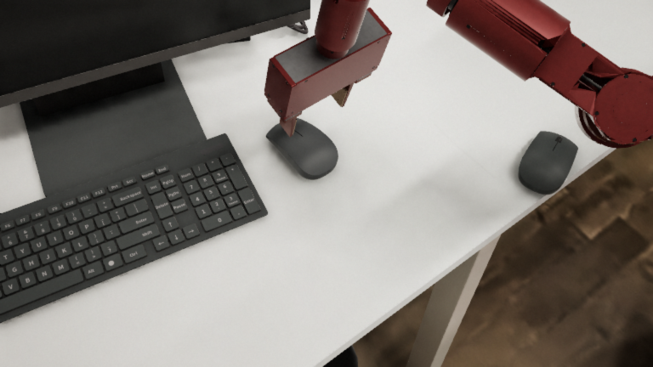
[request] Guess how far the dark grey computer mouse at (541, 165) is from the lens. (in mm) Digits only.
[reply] 937
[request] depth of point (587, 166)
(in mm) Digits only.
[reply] 987
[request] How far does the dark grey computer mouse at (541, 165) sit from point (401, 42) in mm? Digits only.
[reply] 305
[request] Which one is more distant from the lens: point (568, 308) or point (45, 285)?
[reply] point (568, 308)
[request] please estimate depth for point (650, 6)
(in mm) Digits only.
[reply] 1176
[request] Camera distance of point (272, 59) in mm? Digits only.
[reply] 770
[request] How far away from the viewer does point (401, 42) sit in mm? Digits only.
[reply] 1104
